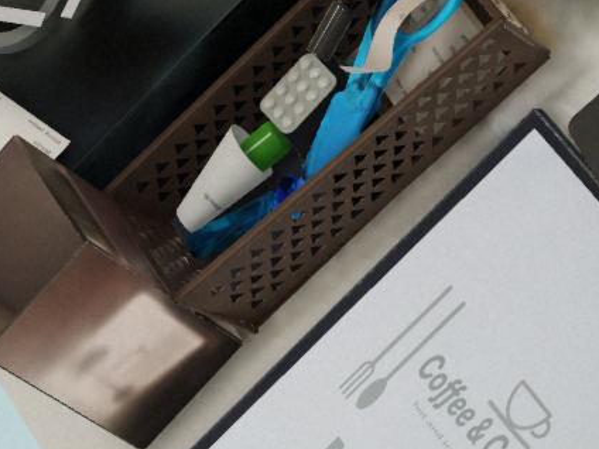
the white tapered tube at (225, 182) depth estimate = 199 centimetres
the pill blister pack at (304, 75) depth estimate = 200 centimetres
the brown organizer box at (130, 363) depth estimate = 197 centimetres
